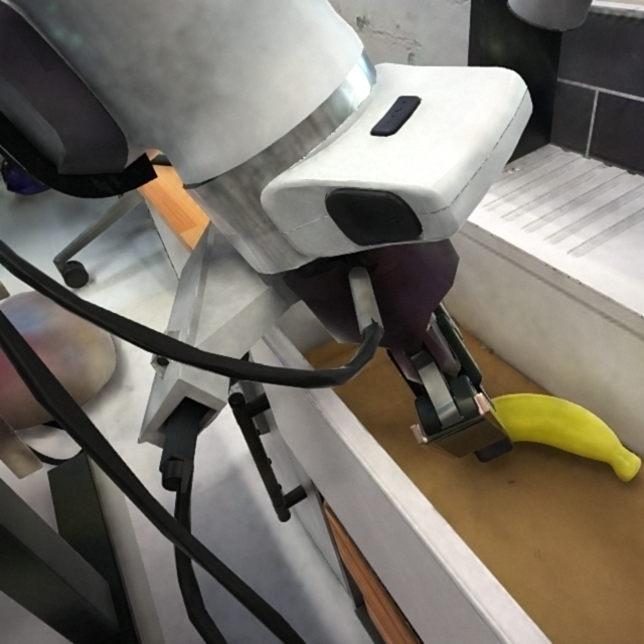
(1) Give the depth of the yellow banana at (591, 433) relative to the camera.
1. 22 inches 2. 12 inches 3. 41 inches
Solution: 2
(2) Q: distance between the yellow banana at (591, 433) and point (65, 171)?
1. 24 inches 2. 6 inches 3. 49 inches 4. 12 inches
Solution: 4
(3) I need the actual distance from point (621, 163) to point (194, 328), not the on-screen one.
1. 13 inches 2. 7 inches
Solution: 1
